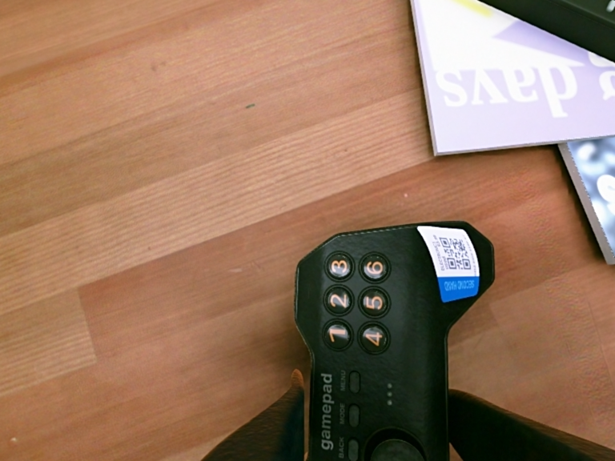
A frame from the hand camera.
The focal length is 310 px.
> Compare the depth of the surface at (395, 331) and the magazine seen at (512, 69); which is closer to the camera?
That's the surface at (395, 331).
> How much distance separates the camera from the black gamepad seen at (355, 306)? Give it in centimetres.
It's 12.2cm away.
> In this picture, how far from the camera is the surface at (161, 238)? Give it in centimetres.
17.8cm, roughly.
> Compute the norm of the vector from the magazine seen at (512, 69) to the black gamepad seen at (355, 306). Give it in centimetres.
I get 15.9cm.
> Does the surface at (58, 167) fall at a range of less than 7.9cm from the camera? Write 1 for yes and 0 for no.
0
